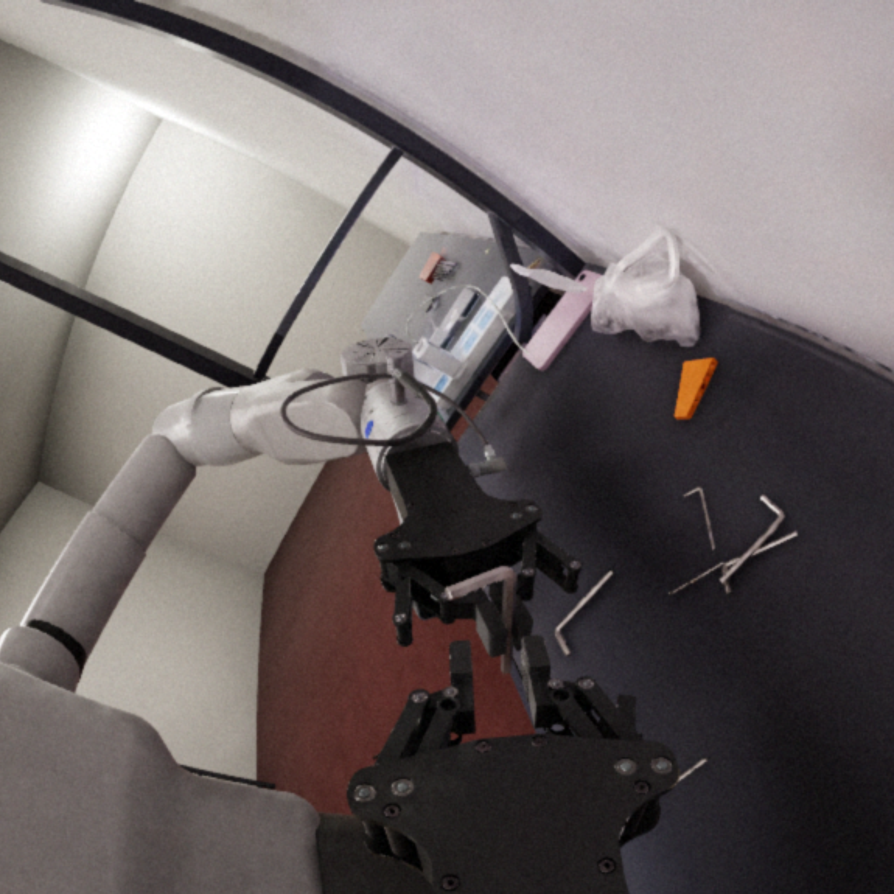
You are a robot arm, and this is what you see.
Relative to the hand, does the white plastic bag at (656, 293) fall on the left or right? right
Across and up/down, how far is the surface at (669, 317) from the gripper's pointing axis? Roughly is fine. right by 8 in, then up by 5 in
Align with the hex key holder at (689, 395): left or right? right
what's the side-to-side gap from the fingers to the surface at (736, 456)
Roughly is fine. right by 8 in
